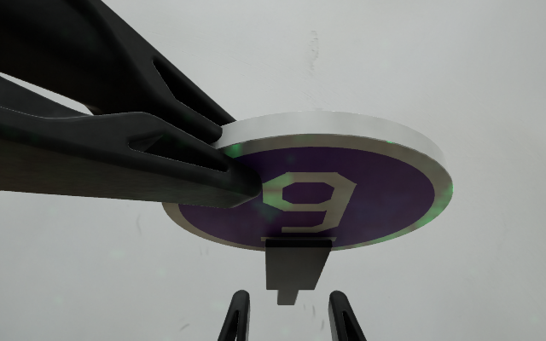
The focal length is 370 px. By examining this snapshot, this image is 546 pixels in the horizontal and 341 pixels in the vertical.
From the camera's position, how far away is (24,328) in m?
0.479

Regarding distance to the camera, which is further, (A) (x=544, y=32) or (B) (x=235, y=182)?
(A) (x=544, y=32)

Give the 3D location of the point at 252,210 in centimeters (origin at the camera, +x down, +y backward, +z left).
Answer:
(0.9, -8.3, 0.5)

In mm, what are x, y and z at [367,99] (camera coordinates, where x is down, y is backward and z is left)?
(-113, -591, -150)

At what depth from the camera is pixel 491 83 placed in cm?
61.8

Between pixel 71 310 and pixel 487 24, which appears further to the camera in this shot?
pixel 487 24

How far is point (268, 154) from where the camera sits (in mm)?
62

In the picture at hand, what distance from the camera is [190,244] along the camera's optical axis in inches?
20.48

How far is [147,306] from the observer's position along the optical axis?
1.635 feet

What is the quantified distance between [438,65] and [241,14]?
13.16 inches

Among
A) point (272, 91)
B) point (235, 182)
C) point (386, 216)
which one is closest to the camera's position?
point (235, 182)

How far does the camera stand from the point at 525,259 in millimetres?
561

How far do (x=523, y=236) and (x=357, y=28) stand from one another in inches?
16.42

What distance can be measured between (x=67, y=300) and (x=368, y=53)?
57.2cm

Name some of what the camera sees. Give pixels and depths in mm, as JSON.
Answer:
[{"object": "black holder", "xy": [304, 265], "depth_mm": 106}, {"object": "number nine disc", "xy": [363, 175], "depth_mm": 68}]

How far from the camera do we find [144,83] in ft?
0.171

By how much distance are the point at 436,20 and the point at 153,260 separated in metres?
0.595

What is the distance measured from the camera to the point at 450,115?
1.964ft
